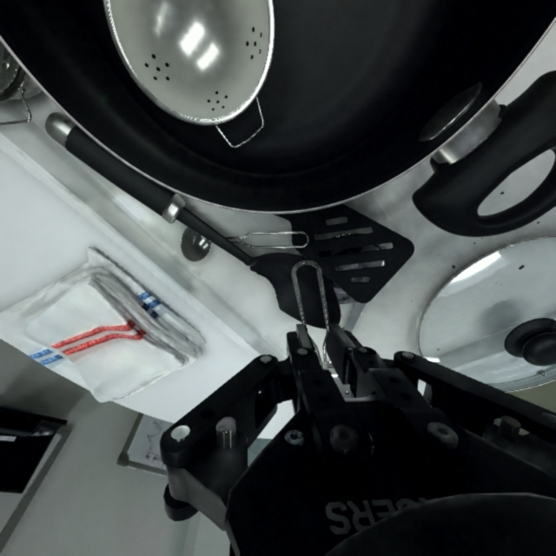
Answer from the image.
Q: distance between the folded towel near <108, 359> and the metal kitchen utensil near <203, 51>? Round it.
0.34 m or so.

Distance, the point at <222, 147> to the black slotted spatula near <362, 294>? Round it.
Somewhere around 0.19 m.

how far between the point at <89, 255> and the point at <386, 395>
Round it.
About 0.32 m.

